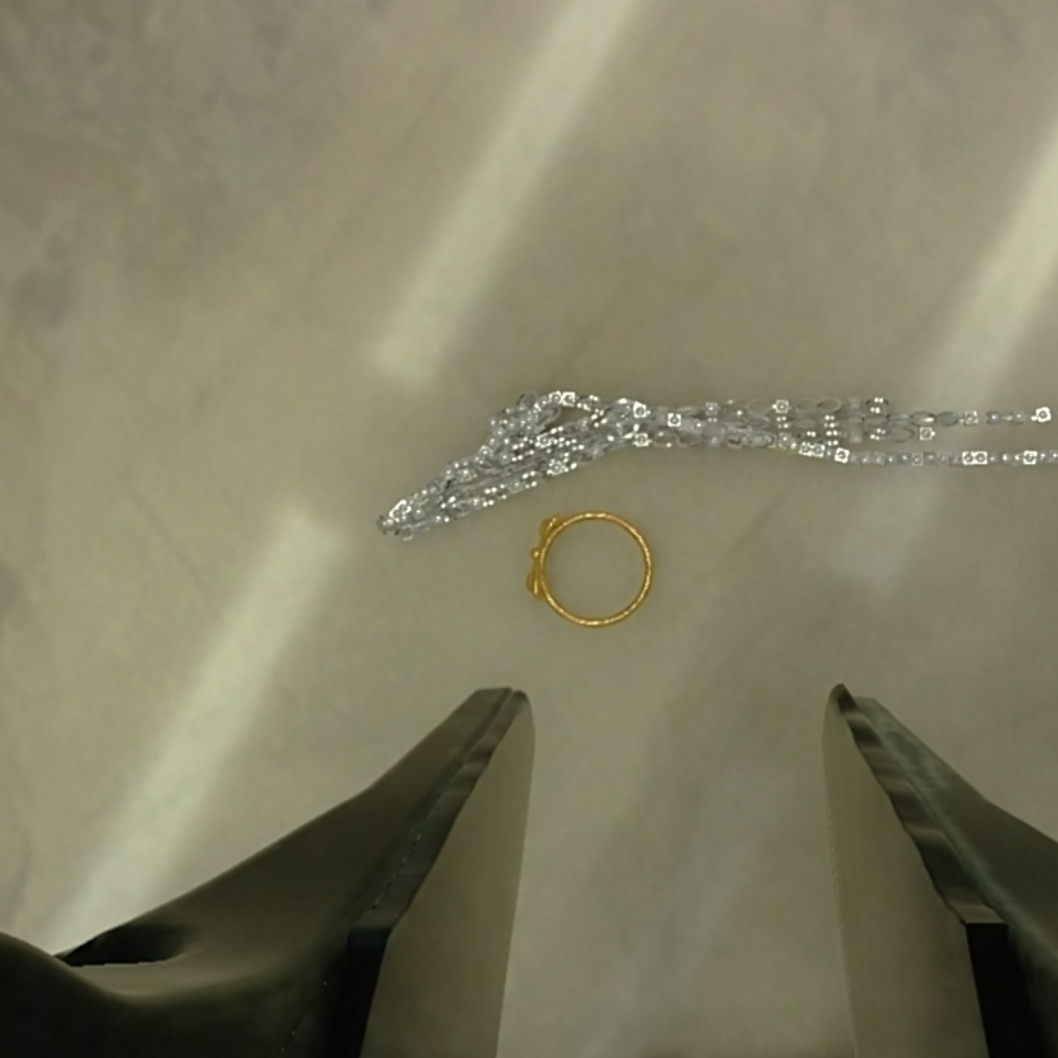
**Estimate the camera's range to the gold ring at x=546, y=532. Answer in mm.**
214mm

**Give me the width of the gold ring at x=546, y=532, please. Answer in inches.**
0.8in

